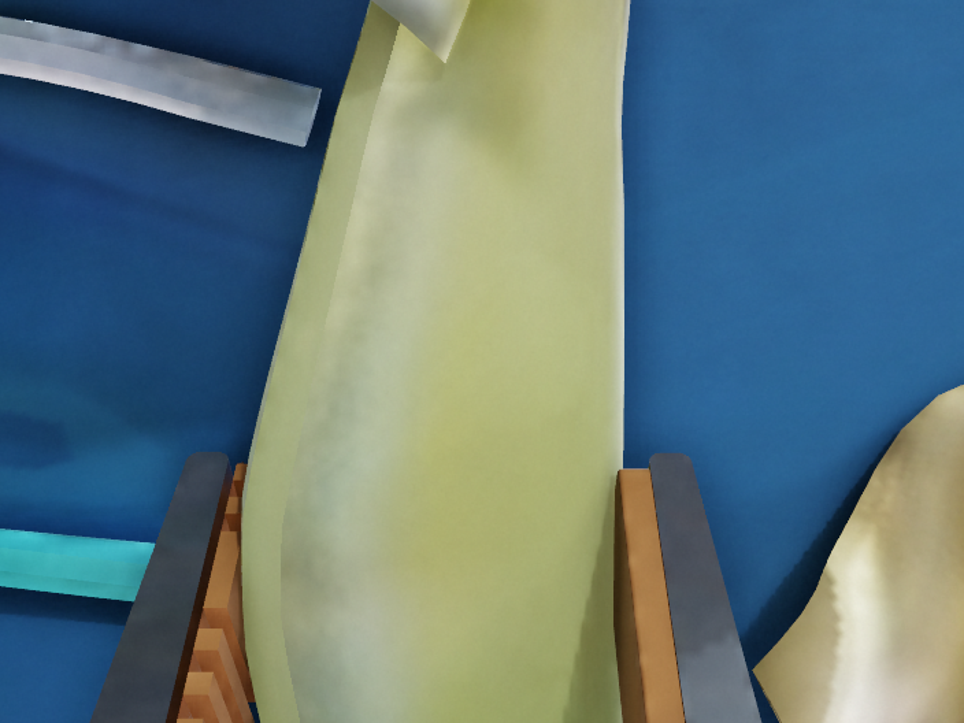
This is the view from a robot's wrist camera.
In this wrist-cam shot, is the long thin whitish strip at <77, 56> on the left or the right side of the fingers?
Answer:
Left
